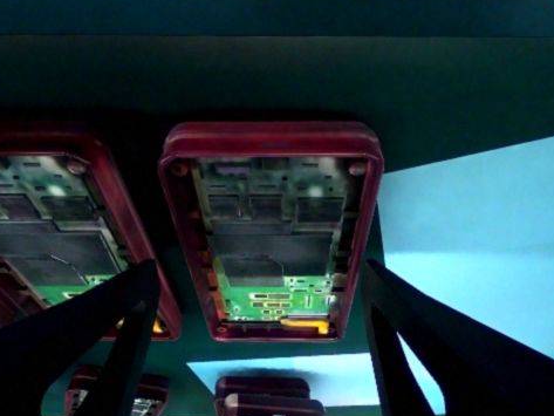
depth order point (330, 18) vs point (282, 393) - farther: Point (282, 393).
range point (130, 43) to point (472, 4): 3.4 inches.
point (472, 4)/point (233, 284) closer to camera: Point (472, 4).
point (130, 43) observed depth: 3.5 inches.
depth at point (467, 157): 4.3 inches.
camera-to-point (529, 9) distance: 3.8 inches.
